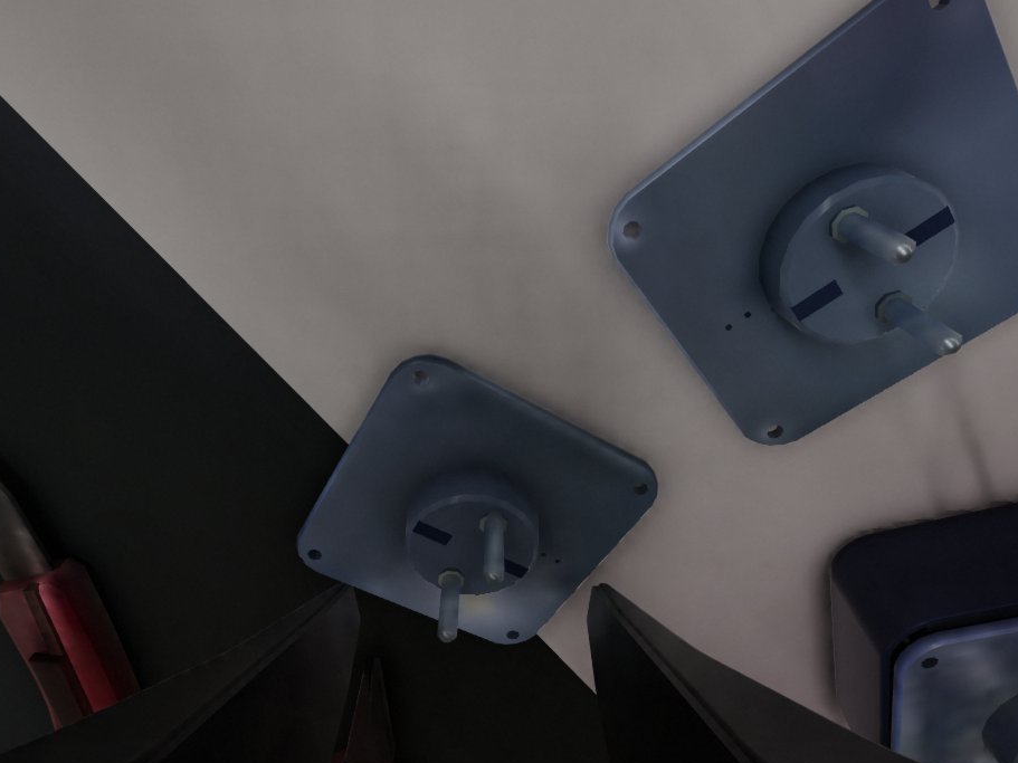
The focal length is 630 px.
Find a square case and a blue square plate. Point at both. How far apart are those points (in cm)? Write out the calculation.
Square case: at (894, 588), depth ≈ 13.3 cm
Blue square plate: at (796, 202), depth ≈ 10.6 cm
Difference across the image ≈ 8.0 cm
Depth difference = 13.3 − 10.6 = 2.7 cm
Total distance = √(difference across the image² + depth difference²) = √(8.0² + 2.7²) = 8.4 cm
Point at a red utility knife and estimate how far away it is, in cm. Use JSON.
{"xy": [82, 639], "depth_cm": 15.2}
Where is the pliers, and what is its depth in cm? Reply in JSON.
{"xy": [373, 713], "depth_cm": 17.0}
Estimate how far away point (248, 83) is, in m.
0.10
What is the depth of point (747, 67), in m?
0.10
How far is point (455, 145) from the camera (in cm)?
10.6
